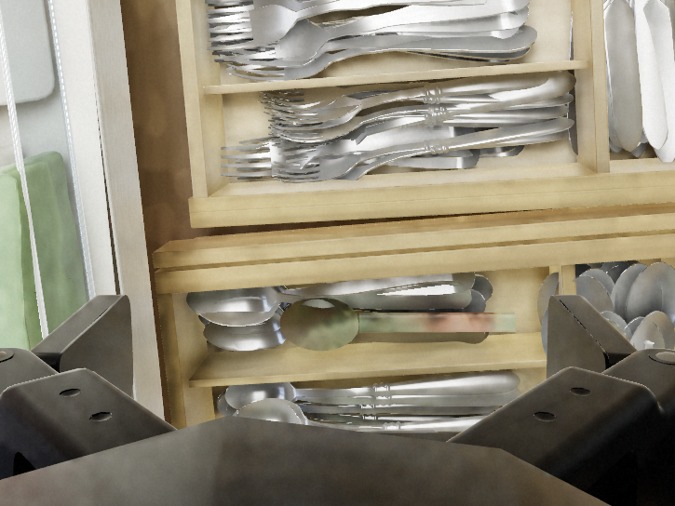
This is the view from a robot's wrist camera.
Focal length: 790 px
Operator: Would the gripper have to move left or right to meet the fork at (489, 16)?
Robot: right
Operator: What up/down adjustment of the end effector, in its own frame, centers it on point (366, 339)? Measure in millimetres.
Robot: down by 115
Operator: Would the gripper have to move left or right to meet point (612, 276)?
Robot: right
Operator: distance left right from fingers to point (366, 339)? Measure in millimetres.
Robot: right by 9
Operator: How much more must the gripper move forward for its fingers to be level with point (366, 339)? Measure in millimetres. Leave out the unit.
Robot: 316
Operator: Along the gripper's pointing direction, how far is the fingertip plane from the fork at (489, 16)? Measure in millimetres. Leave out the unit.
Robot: 322
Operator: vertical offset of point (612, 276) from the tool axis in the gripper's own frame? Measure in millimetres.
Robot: down by 66
